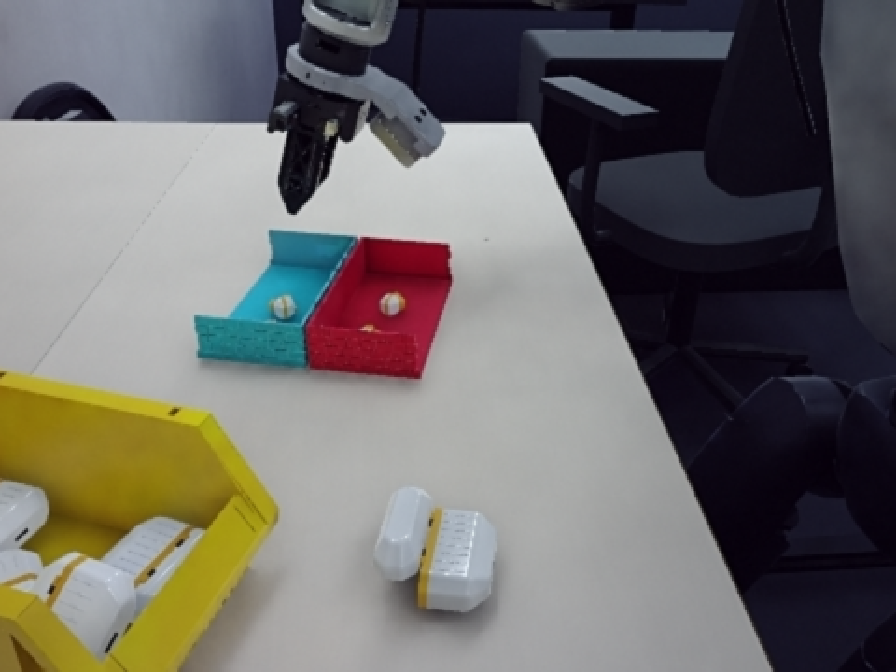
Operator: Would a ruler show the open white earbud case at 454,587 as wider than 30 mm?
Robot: yes
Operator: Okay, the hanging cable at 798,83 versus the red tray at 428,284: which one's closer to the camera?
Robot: the red tray
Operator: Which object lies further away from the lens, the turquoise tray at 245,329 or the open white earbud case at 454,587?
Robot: The turquoise tray is further.
